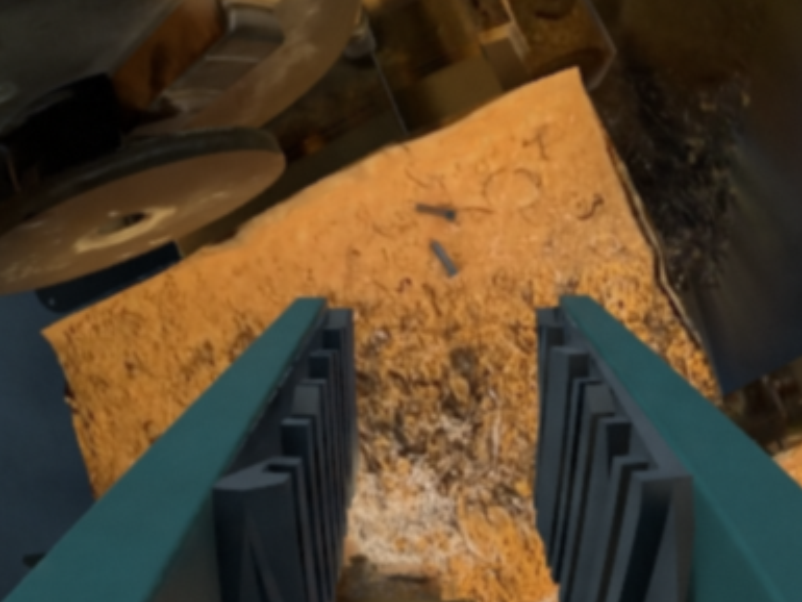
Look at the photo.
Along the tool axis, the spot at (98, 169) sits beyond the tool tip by 3.0 inches.
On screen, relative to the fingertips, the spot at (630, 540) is lower.
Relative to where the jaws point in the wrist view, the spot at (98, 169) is 1.0 inches up.
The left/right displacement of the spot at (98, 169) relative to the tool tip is 3.6 inches to the left.
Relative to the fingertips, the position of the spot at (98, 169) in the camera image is higher.
